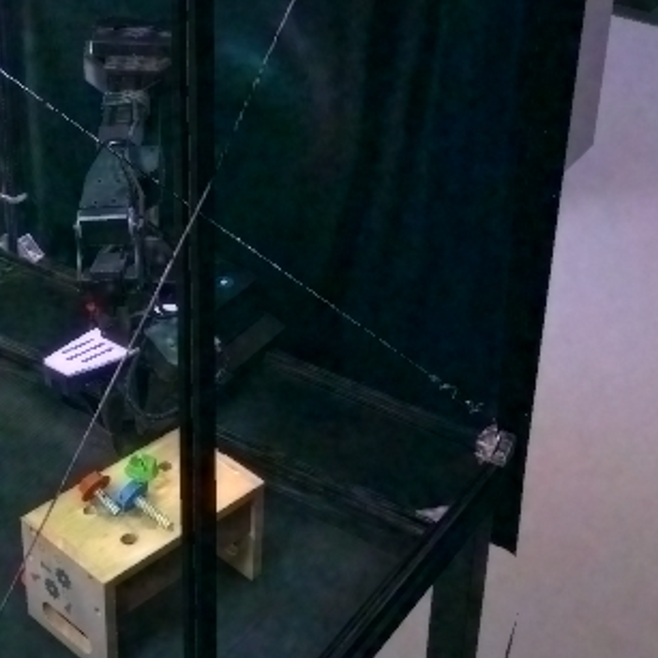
Can you tell if the spot at column 455, row 566 is more than 8 feet away from the camera? (yes/no)
Answer: no
Give the depth of the spot at column 549, row 116 relative to the camera. I need it in feet.
Answer: Estimated at 5.2 feet.
Please report the distance between the lens and the spot at column 331, row 601. I need it in feet.
Answer: Maybe 5.4 feet.
In the actual world, the spot at column 331, row 601 is how far from the spot at column 260, row 84? I need it in feet.
Answer: I get 2.1 feet.
Is the spot at column 389, row 571 more distant from the camera than 2.6 feet? (yes/no)
Answer: yes
What's the depth to the spot at column 281, row 481? I need it in feet.
Answer: About 5.9 feet from the camera.
Are the camera and the spot at column 521, row 361 separated by more than 9 feet? (yes/no)
Answer: no
How far back from the lens is the spot at column 260, row 84? I need it in feet.
Answer: Estimated at 6.3 feet.
